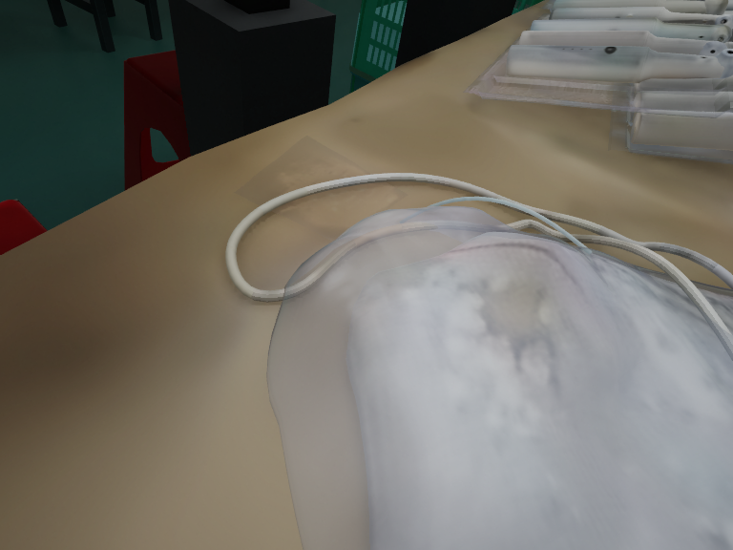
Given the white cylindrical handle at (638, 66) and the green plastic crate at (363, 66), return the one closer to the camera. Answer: The white cylindrical handle.
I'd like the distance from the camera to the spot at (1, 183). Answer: 54 in.
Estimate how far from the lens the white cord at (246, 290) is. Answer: 9 in.
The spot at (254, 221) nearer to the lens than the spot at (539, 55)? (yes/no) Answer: Yes.
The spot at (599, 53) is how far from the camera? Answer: 17 in.
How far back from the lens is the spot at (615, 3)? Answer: 23 in.
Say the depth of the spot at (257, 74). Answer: 21 in.
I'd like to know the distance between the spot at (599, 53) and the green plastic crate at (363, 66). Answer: 41 in.
